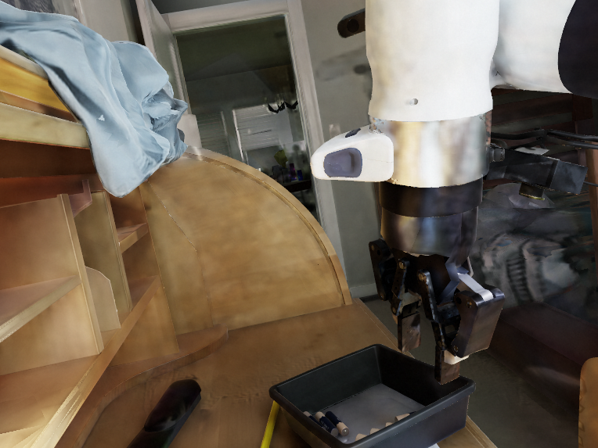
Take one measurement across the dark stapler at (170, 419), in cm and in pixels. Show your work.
Actual size ≈ 4.6 cm
Endpoints: (153, 408), (181, 427)
Size in the image = √((181 - 153)² + (427 - 408)²) = 34 px
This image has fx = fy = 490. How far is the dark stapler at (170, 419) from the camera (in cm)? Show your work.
Depth = focal length · actual size / size in the image = 490 · 4.6 / 34 = 66.3 cm
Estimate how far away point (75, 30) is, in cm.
36.5
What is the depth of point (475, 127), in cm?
32.5
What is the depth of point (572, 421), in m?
1.71
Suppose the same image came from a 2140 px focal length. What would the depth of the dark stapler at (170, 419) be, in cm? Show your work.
Depth = focal length · actual size / size in the image = 2140 · 4.6 / 34 = 289.5 cm
